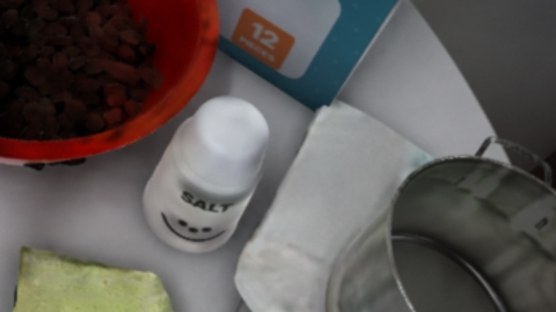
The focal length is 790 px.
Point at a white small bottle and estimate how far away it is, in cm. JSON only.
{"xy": [197, 197], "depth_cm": 31.6}
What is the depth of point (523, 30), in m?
0.959
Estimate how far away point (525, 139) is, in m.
1.111
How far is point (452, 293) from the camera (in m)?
0.353
